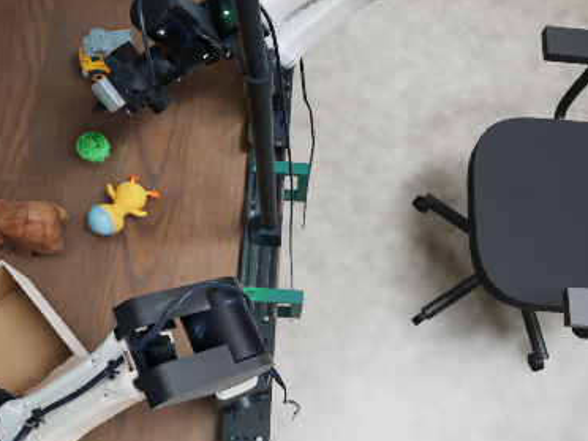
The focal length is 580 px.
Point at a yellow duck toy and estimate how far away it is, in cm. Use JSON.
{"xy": [127, 192], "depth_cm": 94.8}
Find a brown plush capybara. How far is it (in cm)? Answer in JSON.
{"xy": [40, 220], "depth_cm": 89.5}
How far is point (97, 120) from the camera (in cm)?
103.0
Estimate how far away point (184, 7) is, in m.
0.740
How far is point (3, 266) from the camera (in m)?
0.860
